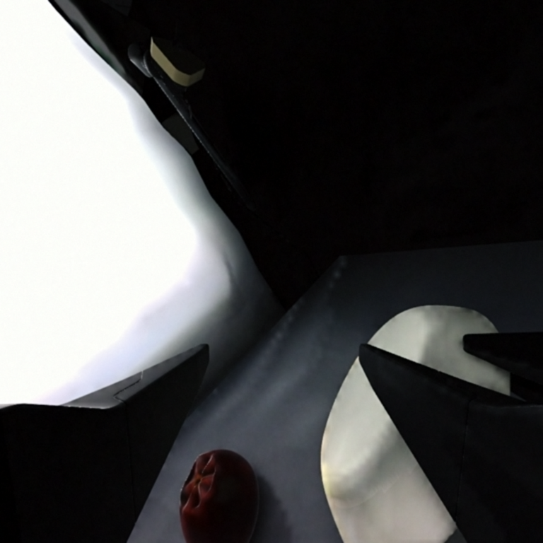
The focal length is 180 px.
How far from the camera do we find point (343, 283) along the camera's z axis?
19.55 inches

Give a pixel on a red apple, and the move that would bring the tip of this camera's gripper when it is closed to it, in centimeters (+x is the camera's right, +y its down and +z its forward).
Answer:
(214,498), offset (-5.8, 16.0, 6.5)

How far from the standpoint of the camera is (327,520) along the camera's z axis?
17.3cm

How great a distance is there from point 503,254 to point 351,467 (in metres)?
0.476

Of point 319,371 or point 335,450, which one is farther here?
point 319,371

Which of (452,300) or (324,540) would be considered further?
(452,300)

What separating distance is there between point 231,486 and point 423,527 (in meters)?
0.173

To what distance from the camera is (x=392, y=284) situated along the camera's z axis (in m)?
0.408

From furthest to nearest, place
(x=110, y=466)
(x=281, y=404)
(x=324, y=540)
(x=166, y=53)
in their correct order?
(x=281, y=404) > (x=166, y=53) > (x=324, y=540) > (x=110, y=466)

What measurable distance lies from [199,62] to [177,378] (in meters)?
0.311

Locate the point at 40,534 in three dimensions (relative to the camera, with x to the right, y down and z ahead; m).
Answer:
(-0.041, 0.047, 0.032)

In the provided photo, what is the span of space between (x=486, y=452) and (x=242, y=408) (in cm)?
34.5

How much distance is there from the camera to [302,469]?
0.212 metres

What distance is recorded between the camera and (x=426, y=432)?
0.060 m

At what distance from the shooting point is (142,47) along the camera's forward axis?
240 mm

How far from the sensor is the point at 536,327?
22.7cm

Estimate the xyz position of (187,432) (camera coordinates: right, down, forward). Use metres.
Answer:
(-0.147, 0.282, 0.321)

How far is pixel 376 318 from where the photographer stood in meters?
0.348
